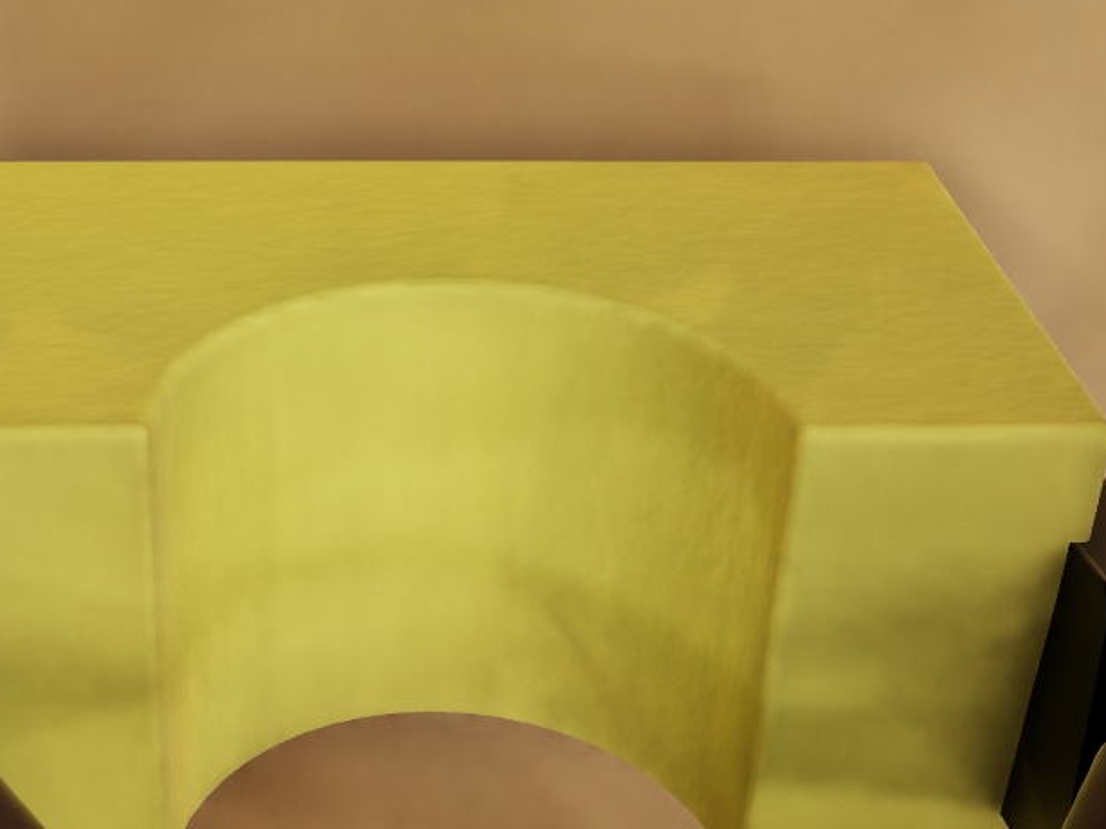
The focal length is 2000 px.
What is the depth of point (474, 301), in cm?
13.3
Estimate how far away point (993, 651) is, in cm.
12.5
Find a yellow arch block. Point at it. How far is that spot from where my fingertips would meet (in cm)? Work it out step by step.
Where the fingertips would meet: pixel (418, 438), depth ~ 16.2 cm
Yellow arch block: pixel (780, 505), depth ~ 12.1 cm
Forward = object depth - fingertip depth = 12.1 - 16.2 = -4.1 cm
Right of the fingertips ~ 1.9 cm
Down from the fingertips ~ 0.1 cm
Distance = sqrt(forward**2 + right**2 + down**2) = sqrt((-4.1)**2 + 1.9**2 + 0.1**2) = 4.5 cm
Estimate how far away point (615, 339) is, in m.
0.131
